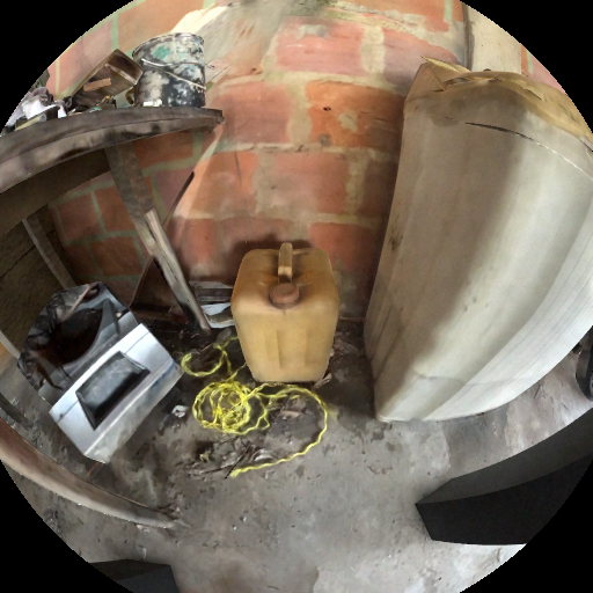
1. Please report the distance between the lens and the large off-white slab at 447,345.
About 32 centimetres
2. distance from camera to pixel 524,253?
About 18 centimetres
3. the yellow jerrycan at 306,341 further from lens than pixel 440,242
Yes
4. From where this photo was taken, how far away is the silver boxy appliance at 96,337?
About 31 centimetres
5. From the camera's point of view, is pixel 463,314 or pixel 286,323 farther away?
Pixel 286,323
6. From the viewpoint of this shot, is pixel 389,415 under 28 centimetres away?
No
